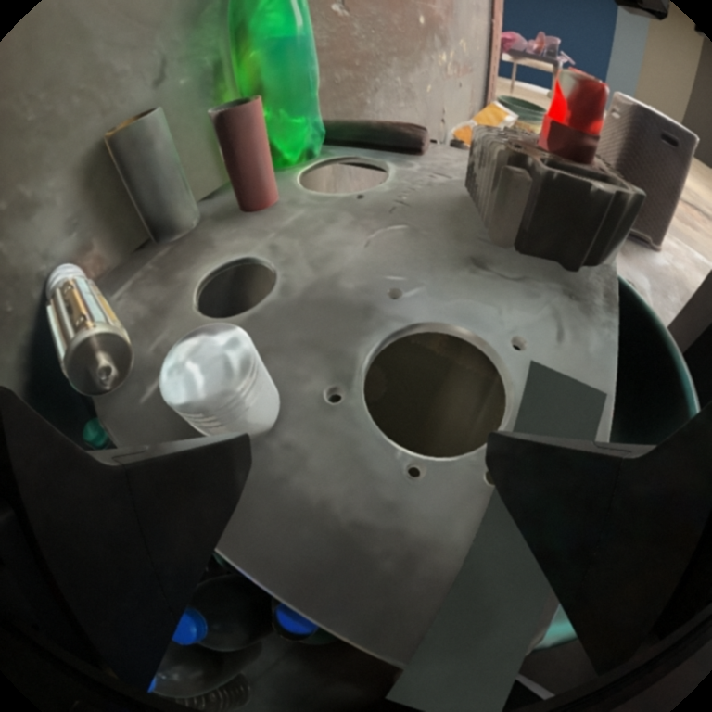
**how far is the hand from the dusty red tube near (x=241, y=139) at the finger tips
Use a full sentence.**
The separation between the fingertips and the dusty red tube near (x=241, y=139) measures 9.7 inches.

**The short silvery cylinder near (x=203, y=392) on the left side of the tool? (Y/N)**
Y

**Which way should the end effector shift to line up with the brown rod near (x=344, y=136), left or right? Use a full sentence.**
Relative to the gripper, the brown rod is on the left.

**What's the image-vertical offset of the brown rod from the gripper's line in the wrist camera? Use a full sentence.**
On the wrist cam picture, the brown rod is away from where the fingers aim, vertically, by 10.7 inches up.

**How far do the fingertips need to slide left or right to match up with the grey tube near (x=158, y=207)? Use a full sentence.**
The arm's lateral step to align the jaws with the grey tube near (x=158, y=207) is 6.8 inches left.

